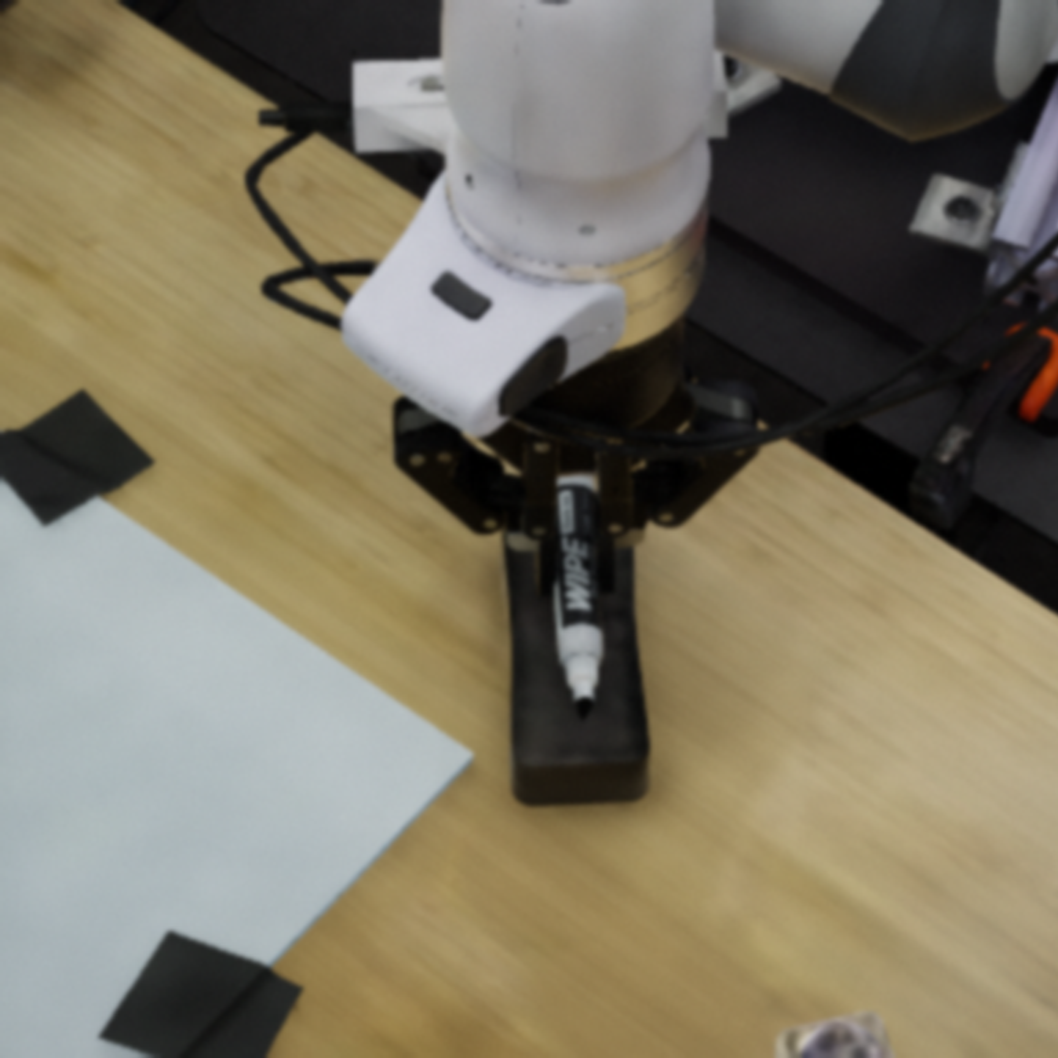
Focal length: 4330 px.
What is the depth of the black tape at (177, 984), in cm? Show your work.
Physical span ≈ 5.6 cm
Edge pixels: (133, 983), (277, 1035)
Apparent span = √((277 - 133)² + (1035 - 983)²) = 153 px
Distance from the camera = focal length × physical span / apparent span = 4330 × 5.6 / 153 = 158.5 cm
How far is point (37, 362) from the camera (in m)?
1.748
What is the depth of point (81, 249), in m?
1.784
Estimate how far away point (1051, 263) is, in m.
1.802
